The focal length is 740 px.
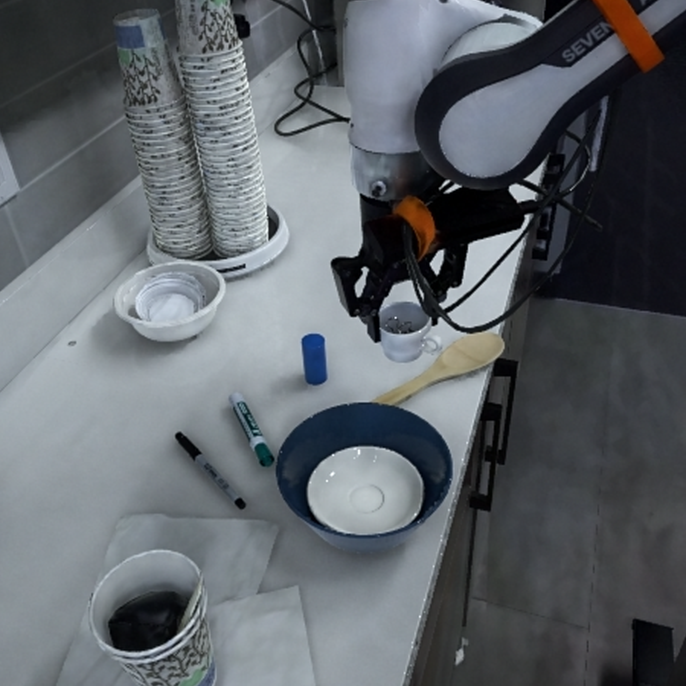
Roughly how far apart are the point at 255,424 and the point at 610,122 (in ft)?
1.672

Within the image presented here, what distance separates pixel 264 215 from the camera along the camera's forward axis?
113.6 cm

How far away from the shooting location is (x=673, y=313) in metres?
2.410

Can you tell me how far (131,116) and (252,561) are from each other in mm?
635

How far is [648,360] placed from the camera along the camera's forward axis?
2.234 metres

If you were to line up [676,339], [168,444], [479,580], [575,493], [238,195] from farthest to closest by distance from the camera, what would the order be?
1. [676,339]
2. [575,493]
3. [479,580]
4. [238,195]
5. [168,444]

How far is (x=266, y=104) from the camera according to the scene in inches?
61.87

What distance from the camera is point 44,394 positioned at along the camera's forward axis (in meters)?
0.944

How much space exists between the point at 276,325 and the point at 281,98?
0.802m

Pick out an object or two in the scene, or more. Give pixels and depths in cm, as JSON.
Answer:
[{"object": "white espresso cup", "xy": [412, 348], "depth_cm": 78.8}, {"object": "dark blue bowl", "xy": [372, 432], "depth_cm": 81.8}, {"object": "paper cup", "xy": [188, 656], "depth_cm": 56.7}]

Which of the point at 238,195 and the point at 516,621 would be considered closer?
the point at 238,195

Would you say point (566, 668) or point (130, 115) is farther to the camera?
point (566, 668)

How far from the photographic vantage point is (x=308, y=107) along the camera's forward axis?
5.499ft

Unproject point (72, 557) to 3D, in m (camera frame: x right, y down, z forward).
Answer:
(-0.273, 0.216, 0.748)

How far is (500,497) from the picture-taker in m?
1.856

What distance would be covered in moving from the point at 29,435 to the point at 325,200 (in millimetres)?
665

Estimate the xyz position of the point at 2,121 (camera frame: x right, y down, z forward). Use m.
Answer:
(-0.421, -0.274, 0.901)

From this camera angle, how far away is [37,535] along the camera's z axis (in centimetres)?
77.0
